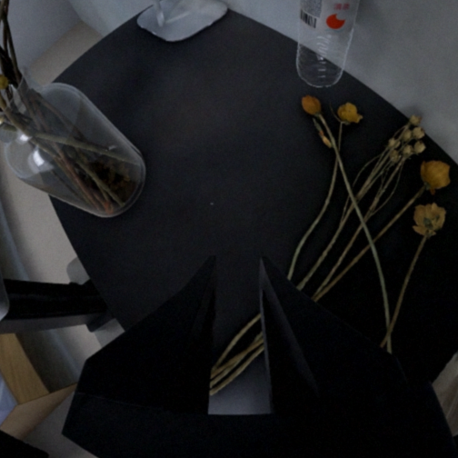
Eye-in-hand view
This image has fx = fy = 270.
Prompt: For a straight-on approach to the clear glass vase seen at (33, 136), what lateral and vertical repositioning does the gripper need first?
Response: Move 16.2 cm to the left and 4.9 cm up to align with the clear glass vase seen at (33, 136).

Prompt: What tool-frame translation puts the tip on the dried flower stem seen at (1, 101)?
Response: 16.8 cm to the left, 8.4 cm up and 5.9 cm forward in the gripper frame.

Prompt: Relative to the hand, does pixel (343, 284) fall on the left or right?
Response: That's right.

Prompt: Fingertips: closer than 50 cm to pixel (124, 218)?
Response: yes

Prompt: Am I supposed to move up or down in my camera frame to point at pixel (343, 284)?
Response: Needs to go down.

Prompt: In gripper-forward terms, how far away is the clear glass vase seen at (33, 136) from the tips?
Response: The clear glass vase seen at (33, 136): 8.1 cm.

Prompt: How should I move, left or right, to get my gripper in line with pixel (218, 326)?
Response: It's left for pixel (218, 326).

Prompt: remaining end effector advance to pixel (218, 326)?
Response: 7.6 cm from the fingertips.

